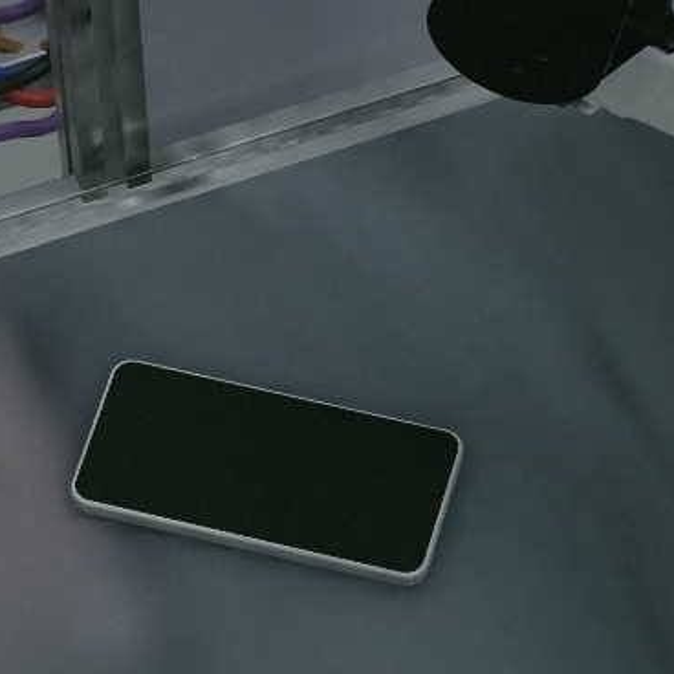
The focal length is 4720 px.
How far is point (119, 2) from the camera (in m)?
1.794
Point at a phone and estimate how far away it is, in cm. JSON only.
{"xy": [141, 440], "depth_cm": 180.5}
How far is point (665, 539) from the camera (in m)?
1.785
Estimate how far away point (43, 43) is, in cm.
192.3
